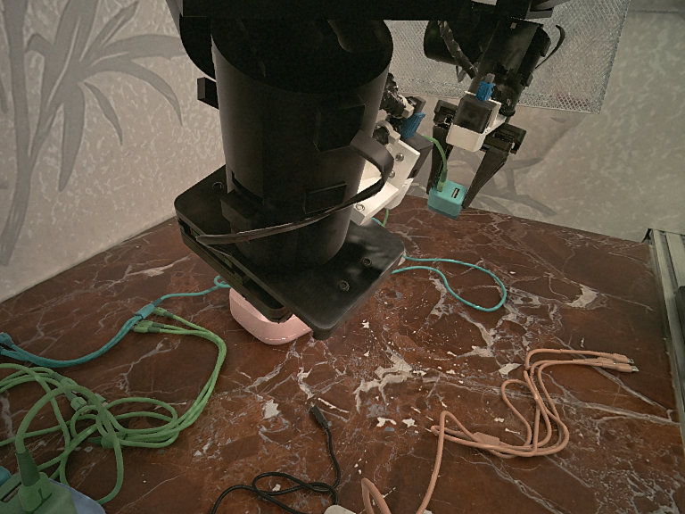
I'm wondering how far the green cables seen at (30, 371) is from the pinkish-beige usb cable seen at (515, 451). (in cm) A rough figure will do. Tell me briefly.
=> Approximately 39 cm.
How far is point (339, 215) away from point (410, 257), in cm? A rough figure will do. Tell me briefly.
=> approx 49 cm
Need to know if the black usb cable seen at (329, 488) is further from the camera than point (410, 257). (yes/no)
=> no
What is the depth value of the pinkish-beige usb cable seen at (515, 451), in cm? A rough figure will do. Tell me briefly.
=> Roughly 37 cm.
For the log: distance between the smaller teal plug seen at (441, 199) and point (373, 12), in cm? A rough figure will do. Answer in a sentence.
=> I'd say 44 cm.
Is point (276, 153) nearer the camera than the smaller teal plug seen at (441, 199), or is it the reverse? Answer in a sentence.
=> Point (276, 153) is in front.
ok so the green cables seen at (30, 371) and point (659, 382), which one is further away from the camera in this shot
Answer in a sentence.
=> Point (659, 382) is farther.
